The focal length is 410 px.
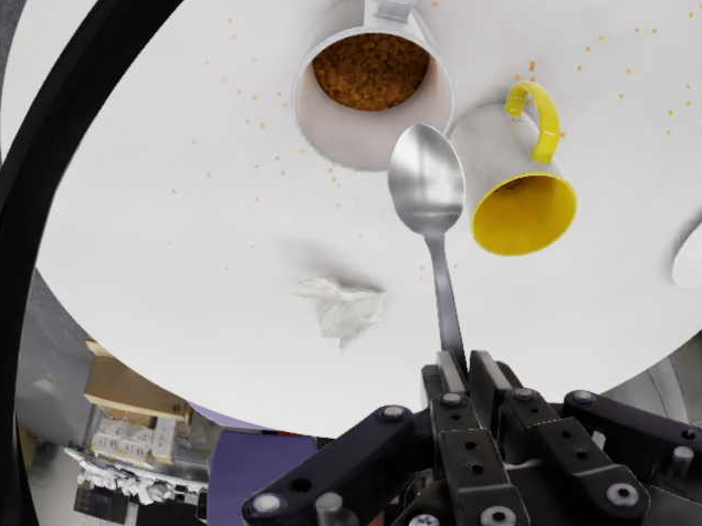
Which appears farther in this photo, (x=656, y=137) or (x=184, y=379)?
(x=184, y=379)

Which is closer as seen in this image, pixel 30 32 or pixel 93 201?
pixel 30 32

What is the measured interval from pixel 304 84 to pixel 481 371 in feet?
0.60

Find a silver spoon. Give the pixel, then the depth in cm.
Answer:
(437, 170), 18.1 cm

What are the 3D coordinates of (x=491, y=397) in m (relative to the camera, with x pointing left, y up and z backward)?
(-0.046, -0.045, -0.124)

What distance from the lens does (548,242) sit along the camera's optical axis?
0.29m

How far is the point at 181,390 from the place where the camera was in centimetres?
76.5

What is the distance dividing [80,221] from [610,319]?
2.507 feet

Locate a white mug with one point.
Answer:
[490, 139]

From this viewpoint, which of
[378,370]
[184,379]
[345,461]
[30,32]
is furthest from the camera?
[184,379]

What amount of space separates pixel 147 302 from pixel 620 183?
0.61 metres

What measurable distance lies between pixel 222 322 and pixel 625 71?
56.1 cm

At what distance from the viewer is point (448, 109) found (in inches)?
8.12

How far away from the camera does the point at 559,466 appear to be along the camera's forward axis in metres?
0.07

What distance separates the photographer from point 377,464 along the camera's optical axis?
0.311 feet

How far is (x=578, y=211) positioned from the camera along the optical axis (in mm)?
388

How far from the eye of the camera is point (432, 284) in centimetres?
48.4

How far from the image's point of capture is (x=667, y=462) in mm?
76

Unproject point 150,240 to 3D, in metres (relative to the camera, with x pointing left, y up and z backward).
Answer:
(0.229, 0.024, -0.429)
